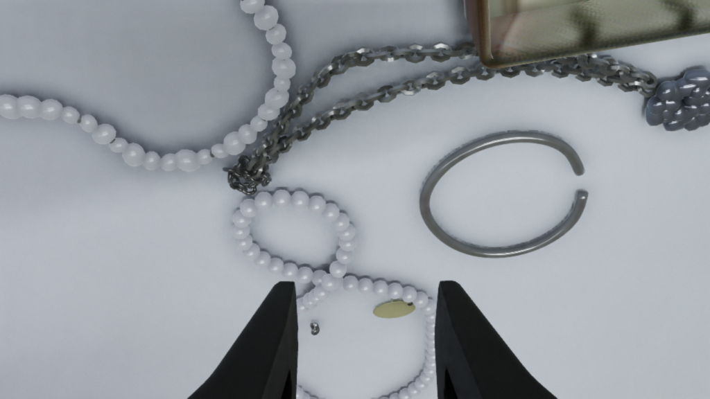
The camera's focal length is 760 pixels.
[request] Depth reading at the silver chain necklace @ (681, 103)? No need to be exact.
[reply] ~25 cm
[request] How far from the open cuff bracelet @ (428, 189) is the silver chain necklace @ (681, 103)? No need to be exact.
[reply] ~9 cm
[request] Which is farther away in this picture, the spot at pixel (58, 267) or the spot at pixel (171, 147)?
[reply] the spot at pixel (58, 267)
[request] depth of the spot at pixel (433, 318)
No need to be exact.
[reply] ~33 cm
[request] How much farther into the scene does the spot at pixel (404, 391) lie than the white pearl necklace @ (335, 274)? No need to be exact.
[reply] ~8 cm
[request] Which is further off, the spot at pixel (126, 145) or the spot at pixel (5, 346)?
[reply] the spot at pixel (5, 346)
